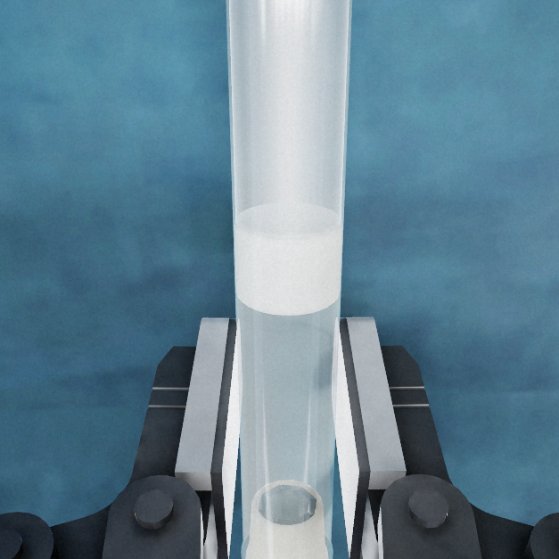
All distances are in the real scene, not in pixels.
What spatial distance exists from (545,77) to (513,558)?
8.9 centimetres

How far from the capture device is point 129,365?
15.9 centimetres

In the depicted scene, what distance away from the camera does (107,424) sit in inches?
6.57

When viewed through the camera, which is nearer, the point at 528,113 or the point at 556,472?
the point at 528,113

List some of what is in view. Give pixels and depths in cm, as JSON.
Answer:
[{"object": "clear tube", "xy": [273, 75], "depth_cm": 9.5}]

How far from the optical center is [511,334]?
6.10 inches

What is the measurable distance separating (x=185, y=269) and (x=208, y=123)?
0.033 m

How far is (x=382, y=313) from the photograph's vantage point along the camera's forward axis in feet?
0.501

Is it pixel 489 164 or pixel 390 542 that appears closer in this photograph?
pixel 390 542

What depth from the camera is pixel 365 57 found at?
0.129m

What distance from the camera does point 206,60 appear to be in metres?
0.129

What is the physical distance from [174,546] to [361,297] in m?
0.080

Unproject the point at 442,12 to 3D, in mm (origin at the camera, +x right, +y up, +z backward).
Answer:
(30, 49, -125)

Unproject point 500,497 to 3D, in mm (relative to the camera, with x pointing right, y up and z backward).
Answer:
(58, -57, -176)

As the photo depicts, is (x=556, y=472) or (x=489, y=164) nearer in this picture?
(x=489, y=164)

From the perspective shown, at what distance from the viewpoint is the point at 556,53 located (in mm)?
128

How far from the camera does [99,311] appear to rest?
0.153m

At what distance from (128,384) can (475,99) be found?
3.96 inches
